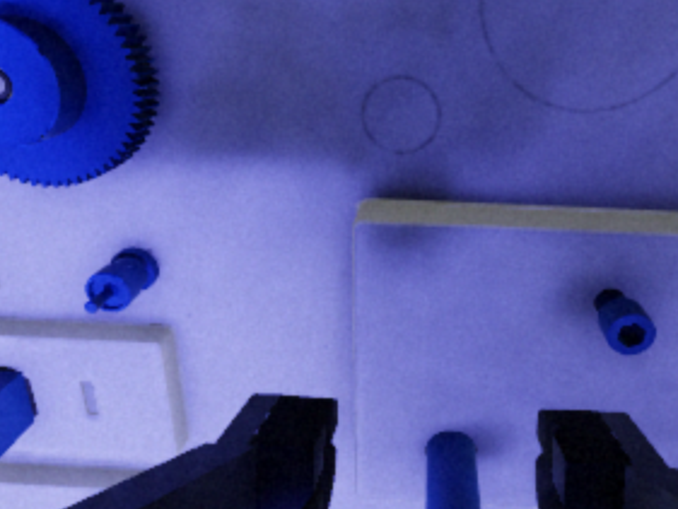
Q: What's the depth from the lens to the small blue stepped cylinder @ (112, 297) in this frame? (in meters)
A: 0.163 m
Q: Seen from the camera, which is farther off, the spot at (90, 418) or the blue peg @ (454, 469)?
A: the spot at (90, 418)
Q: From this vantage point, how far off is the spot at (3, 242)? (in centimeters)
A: 17.8 cm
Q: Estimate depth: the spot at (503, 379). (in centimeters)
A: 15.1 cm
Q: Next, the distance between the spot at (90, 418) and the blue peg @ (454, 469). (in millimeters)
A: 126 mm
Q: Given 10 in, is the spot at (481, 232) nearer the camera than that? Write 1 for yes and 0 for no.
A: 1
